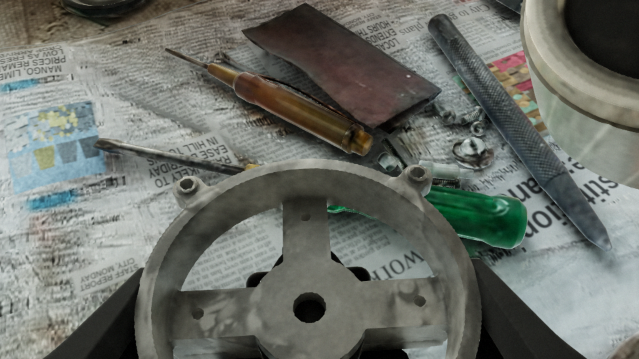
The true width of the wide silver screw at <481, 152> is 1.9 centimeters.
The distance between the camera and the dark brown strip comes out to 23.7 centimeters.
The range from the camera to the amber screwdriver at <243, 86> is 24.2 centimeters.
